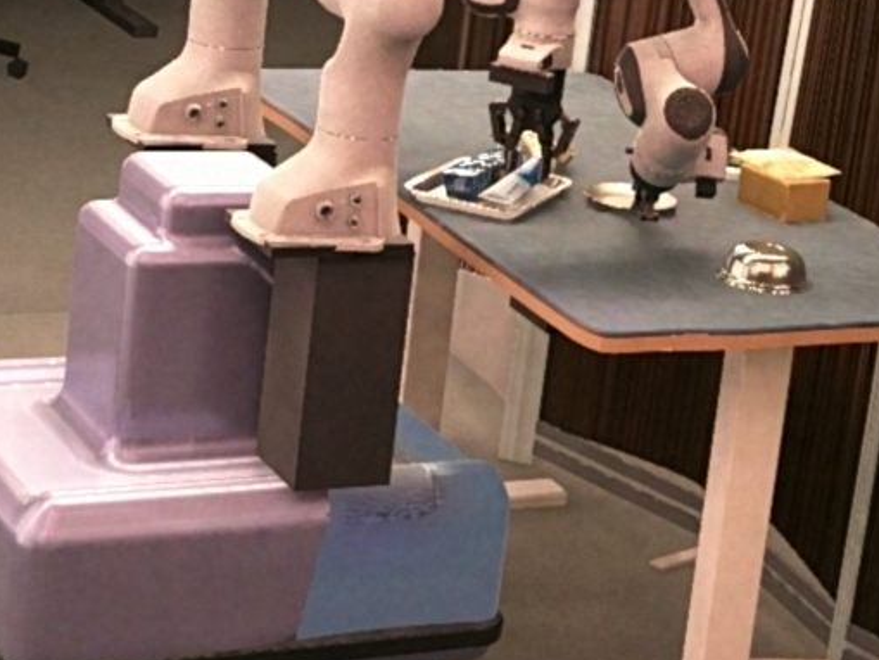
<question>Any idea how wide the silver bowl seen at (779, 261) is?</question>
<answer>Around 11 cm across.</answer>
<question>Looking at this photo, what's the depth of the yellow snack bag seen at (790, 165)?</question>
<answer>424 cm from the camera.</answer>
<question>The yellow snack bag seen at (790, 165) from the brown cardboard box seen at (783, 208), distance?</question>
<answer>My estimate is 8 cm.</answer>
<question>Estimate depth: the silver bowl seen at (779, 261).</question>
<answer>I'd estimate 384 cm.</answer>
